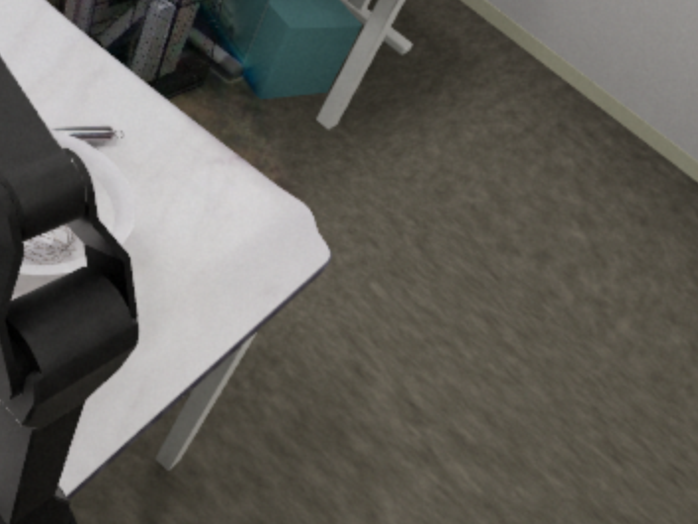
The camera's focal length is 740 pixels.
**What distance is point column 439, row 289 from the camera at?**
2.28 m

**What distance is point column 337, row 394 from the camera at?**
1.85 m

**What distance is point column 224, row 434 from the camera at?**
1.64 m

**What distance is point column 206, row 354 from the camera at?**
0.90 m

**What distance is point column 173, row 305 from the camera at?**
0.92 m

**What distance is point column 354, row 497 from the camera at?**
1.69 m

